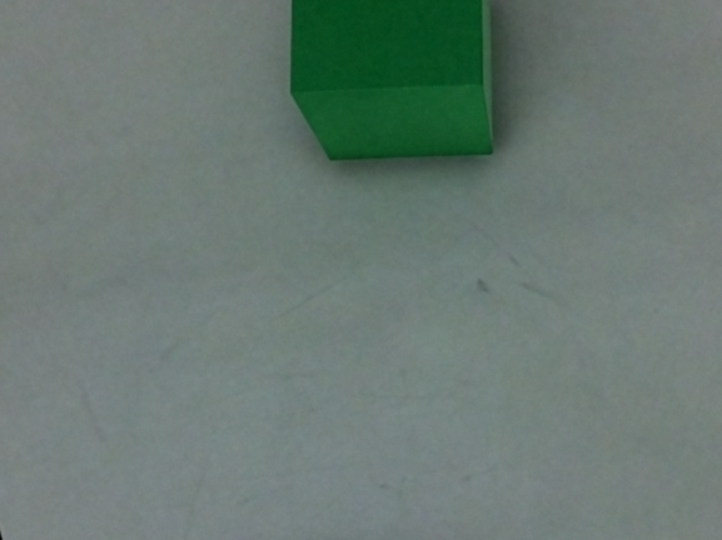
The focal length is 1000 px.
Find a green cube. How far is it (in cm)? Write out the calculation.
Pixel: (387, 19)
Endpoints: (291, 39), (490, 35)
Apparent size = √((490 - 291)² + (39 - 35)²) = 199 px
True size ≈ 5.2 cm
Depth = focal length · true size / apparent size = 1000 · 5.2 / 199 = 26.1 cm
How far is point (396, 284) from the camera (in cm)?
30.1
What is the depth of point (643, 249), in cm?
29.6
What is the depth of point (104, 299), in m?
0.308
